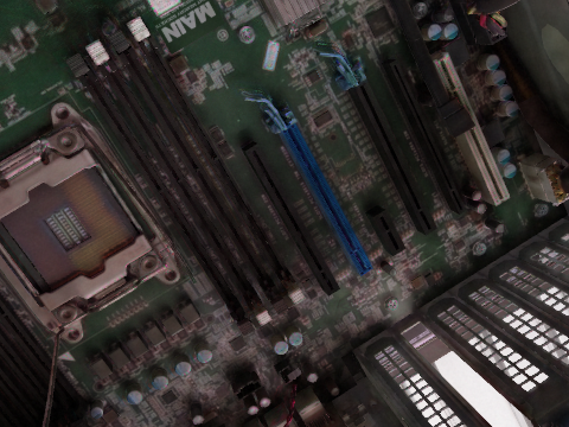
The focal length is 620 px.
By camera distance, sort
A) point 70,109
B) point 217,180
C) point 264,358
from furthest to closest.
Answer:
point 264,358 > point 217,180 > point 70,109

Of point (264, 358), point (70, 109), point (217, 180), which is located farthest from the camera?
point (264, 358)

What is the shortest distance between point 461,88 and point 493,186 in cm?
5.6

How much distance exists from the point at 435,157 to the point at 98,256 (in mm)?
176

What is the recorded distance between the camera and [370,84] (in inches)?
12.35

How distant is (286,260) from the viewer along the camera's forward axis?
325mm

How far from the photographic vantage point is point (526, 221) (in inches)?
13.93

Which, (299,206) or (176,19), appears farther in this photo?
(299,206)

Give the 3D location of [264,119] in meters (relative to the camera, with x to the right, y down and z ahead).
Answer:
(-0.010, -0.047, 0.305)

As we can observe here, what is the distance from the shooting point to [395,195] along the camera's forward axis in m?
0.331

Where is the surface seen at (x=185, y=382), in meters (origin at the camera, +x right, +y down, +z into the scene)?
(-0.053, 0.090, 0.327)

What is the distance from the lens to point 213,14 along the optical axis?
11.31 inches

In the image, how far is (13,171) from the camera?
0.908 feet

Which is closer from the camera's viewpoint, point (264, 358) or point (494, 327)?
point (494, 327)

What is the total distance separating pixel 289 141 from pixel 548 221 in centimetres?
16.3

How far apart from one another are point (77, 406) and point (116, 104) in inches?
5.92

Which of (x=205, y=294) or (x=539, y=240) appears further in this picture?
(x=539, y=240)

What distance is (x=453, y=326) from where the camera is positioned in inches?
14.28

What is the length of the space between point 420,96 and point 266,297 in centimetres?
13.1

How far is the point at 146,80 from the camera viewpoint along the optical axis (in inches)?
11.05

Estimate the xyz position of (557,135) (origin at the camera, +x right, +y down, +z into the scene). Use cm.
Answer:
(13.8, -3.9, 31.8)

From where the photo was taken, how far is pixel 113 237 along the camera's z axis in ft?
0.972

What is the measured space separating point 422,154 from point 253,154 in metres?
0.094
